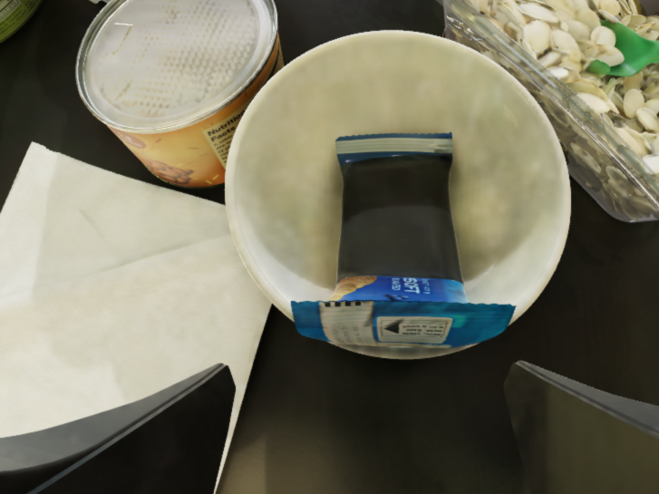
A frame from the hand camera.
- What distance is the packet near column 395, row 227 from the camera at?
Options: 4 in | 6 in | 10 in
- 6 in
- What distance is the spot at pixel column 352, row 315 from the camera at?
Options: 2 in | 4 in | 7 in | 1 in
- 4 in
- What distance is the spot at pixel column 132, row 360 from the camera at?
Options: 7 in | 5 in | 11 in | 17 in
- 7 in
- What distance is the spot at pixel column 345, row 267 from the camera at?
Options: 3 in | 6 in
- 6 in
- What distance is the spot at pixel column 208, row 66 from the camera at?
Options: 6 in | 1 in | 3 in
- 6 in
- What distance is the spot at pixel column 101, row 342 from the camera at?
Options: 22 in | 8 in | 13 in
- 8 in
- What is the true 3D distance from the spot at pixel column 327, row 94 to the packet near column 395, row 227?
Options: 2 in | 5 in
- 2 in
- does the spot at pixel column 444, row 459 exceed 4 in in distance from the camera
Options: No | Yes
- Yes
